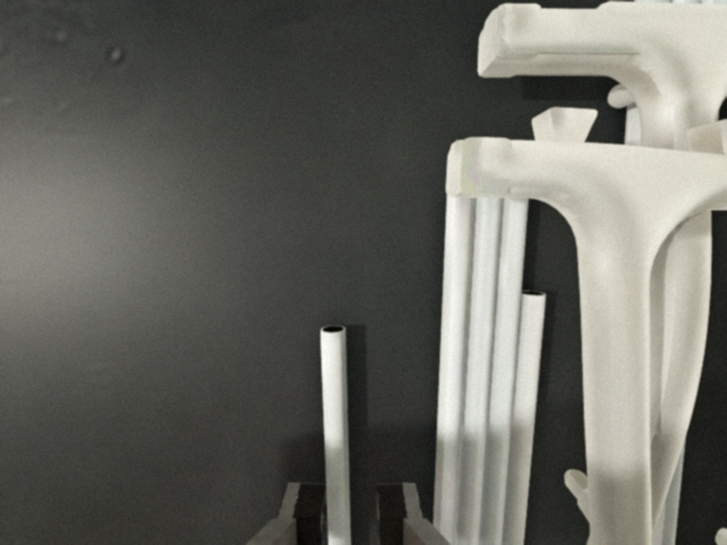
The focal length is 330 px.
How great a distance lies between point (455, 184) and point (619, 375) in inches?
2.65

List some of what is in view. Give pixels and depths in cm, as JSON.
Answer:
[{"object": "white pole", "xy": [342, 495], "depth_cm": 13.5}]

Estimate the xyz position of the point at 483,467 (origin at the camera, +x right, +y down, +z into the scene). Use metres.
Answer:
(0.050, 0.081, 0.138)

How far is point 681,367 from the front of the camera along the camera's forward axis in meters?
0.104

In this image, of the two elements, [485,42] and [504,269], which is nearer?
[485,42]

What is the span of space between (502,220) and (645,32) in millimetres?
62

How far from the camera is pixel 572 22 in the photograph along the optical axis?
0.289 ft

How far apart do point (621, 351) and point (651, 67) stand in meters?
0.079

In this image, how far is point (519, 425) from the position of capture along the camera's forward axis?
0.134 meters

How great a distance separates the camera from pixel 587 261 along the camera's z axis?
0.090 metres

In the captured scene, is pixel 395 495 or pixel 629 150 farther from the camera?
pixel 395 495

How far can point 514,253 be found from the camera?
0.401 ft

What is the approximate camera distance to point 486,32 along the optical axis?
95 mm

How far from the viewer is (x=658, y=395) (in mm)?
108

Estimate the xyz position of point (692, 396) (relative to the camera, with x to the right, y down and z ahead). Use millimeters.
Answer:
(105, 40, 106)

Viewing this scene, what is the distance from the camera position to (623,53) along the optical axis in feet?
0.298

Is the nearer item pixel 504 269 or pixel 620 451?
pixel 620 451
